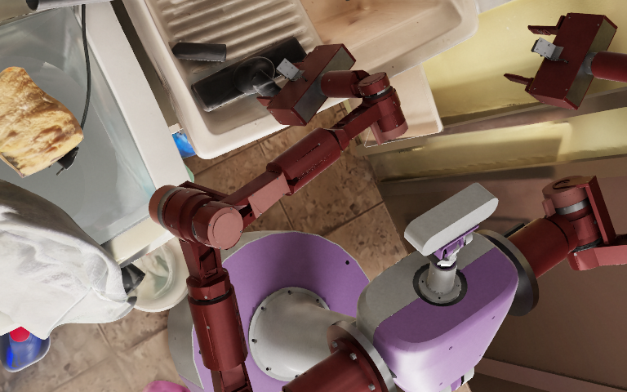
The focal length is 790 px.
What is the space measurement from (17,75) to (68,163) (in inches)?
6.64

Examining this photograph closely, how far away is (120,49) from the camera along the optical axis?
1.39 metres

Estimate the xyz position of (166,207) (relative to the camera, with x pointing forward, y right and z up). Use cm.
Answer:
(116.3, -21.7, -1.7)

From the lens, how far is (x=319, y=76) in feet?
4.55

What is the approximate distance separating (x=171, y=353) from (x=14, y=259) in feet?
3.37

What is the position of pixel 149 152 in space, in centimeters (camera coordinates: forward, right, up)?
(143.1, -29.6, 7.9)

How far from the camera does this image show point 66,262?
1363mm

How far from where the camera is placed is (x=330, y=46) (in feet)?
4.71

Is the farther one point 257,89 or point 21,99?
point 257,89

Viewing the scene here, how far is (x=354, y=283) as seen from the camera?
2238mm

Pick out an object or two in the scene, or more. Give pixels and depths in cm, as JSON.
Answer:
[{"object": "dark tube", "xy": [197, 51], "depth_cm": 153.0}, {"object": "black power cord", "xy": [89, 69], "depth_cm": 136.0}, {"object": "white cloth", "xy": [36, 249], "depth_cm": 131.3}, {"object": "sponge", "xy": [36, 115], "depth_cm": 127.8}]

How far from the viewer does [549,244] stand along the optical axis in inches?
57.72

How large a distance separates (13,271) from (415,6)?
108.2 centimetres

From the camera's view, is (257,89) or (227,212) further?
(257,89)

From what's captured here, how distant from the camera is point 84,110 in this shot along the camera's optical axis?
1.36 meters

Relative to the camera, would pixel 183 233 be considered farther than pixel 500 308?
No

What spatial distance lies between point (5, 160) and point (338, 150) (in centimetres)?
54.0

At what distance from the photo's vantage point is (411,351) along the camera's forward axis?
1.25m
